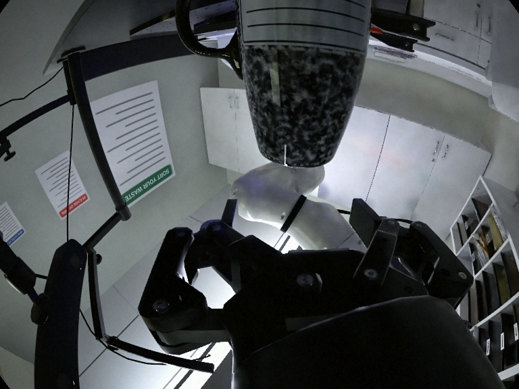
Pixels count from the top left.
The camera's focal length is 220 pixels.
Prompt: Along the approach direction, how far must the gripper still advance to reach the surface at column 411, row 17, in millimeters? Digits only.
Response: 38

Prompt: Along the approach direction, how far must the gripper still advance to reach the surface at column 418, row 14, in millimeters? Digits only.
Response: 35

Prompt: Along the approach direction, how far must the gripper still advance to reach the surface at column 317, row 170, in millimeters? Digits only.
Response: 318

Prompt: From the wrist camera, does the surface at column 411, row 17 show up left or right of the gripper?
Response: right

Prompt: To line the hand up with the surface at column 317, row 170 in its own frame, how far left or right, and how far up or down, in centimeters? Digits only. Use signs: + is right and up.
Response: (+11.2, -6.6)

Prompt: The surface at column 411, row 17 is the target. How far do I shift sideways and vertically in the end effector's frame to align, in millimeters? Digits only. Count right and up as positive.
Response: (+133, +190)

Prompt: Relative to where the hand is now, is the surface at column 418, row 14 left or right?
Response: right

